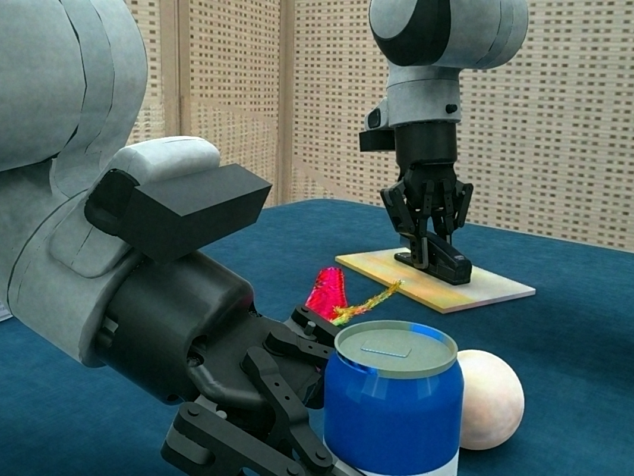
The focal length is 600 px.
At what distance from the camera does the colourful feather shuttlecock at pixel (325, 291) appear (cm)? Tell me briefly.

Close to 55.4 centimeters.

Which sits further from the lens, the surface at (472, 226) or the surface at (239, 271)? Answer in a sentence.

The surface at (472, 226) sits farther back.

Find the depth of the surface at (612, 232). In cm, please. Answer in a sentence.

Its depth is about 122.9 centimeters.

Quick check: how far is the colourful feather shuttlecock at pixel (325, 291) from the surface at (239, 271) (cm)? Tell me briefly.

About 20.8 centimeters.

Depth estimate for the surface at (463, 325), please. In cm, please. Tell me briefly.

Close to 59.4 centimeters.

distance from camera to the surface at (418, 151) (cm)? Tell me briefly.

About 69.6 centimeters.

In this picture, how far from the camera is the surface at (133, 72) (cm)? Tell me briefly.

Looks like 30.5 centimeters.

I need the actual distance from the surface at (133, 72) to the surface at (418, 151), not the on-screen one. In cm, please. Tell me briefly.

Straight line: 44.5 centimeters.

